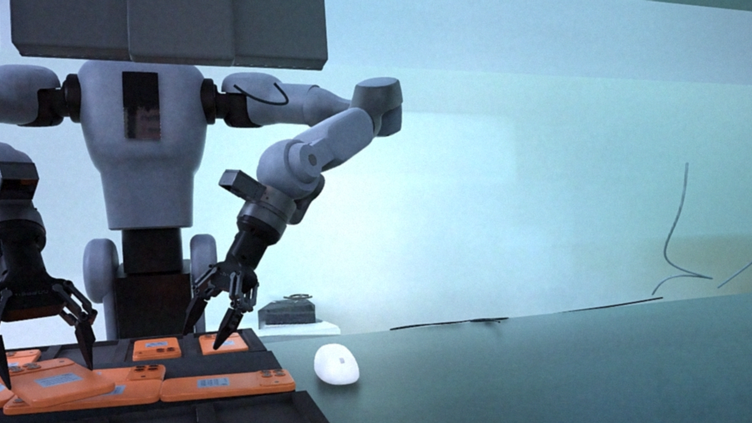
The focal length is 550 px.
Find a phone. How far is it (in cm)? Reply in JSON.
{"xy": [220, 390], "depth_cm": 66.8}
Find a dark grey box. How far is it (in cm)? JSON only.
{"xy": [306, 311], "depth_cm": 205.4}
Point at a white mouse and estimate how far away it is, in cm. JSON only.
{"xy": [333, 370], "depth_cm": 77.9}
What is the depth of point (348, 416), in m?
0.652
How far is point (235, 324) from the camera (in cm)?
76.9
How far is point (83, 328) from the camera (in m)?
0.638
